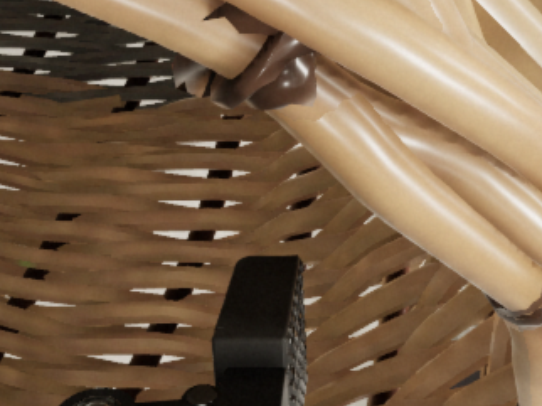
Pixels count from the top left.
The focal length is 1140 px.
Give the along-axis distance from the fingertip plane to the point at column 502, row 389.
1.3 centimetres
